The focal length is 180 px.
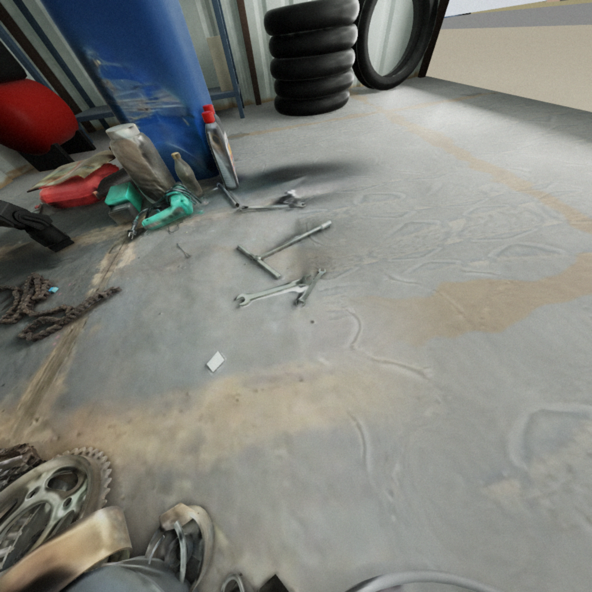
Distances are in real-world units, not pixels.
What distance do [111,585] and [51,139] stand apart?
1922 millimetres

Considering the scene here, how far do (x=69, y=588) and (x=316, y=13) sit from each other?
195.9 cm

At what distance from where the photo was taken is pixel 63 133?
1.140 metres

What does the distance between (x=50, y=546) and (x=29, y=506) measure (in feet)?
0.450

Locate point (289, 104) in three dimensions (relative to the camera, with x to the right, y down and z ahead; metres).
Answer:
(-0.043, -1.340, 1.297)

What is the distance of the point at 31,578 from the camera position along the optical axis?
0.173m

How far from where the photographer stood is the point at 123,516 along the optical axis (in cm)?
24.2

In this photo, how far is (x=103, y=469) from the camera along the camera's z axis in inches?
11.21

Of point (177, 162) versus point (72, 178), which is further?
point (72, 178)

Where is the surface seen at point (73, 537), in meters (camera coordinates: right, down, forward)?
(-0.237, 0.258, 0.197)

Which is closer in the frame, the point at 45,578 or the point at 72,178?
the point at 45,578

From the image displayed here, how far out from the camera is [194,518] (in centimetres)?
23.8

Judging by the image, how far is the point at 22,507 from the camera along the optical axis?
25.5 centimetres

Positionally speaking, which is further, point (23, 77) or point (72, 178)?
point (23, 77)

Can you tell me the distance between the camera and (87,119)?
1329mm

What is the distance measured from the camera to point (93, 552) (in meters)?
0.195

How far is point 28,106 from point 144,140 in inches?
41.09
